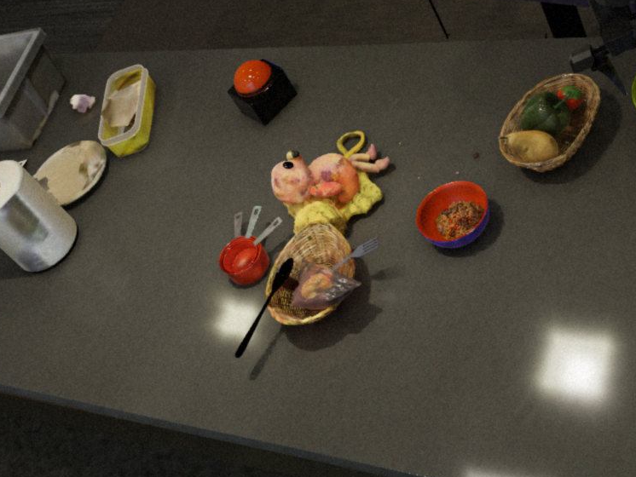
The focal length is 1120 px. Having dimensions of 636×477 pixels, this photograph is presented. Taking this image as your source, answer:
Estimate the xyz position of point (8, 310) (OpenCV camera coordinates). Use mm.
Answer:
(-685, 159, 2470)

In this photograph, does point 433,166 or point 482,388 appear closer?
point 482,388

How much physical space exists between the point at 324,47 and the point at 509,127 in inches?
24.43

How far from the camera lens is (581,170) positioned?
2.018 m

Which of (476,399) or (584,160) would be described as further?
(584,160)

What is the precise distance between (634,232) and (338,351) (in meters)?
0.555

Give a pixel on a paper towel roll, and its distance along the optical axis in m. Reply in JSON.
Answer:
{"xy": [31, 234], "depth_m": 2.408}

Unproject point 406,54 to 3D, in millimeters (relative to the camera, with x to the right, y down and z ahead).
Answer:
(190, -395, 2411)

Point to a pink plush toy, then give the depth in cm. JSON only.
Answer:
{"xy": [291, 182], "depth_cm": 213.3}

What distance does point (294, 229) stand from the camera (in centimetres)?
218.0

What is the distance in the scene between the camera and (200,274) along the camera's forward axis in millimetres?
2277

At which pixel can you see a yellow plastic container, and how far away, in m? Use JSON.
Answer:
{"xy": [118, 136], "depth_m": 2.561}

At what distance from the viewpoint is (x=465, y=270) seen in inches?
78.57

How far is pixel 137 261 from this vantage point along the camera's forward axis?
2.384 m

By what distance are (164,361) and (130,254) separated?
0.326 metres

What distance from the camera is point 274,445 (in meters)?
1.950

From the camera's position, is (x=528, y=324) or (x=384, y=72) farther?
(x=384, y=72)

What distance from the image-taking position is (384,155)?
225.7 cm

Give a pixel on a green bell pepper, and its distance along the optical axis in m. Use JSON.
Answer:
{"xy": [547, 116], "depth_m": 2.016}

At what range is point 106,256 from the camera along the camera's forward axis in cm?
243.5

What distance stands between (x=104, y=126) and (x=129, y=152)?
91mm
